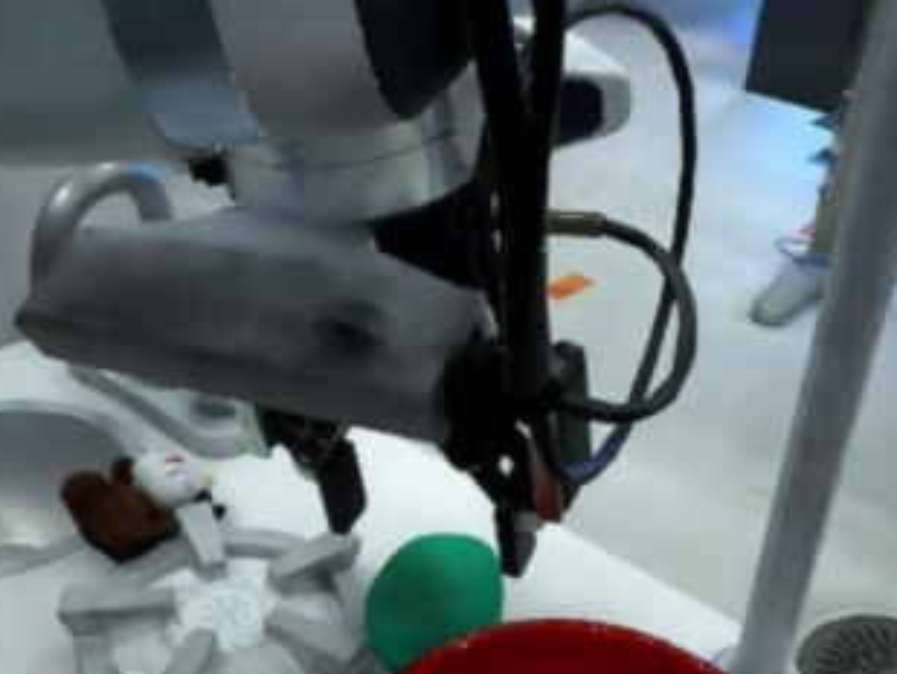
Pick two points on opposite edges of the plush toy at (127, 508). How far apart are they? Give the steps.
Physical size ≈ 7.8 cm
Edges: (76, 526), (214, 478)
Apparent size = √((214 − 76)² + (526 − 478)²) = 146 px
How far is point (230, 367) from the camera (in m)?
0.28
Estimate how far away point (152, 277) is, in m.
0.30
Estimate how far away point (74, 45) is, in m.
0.20
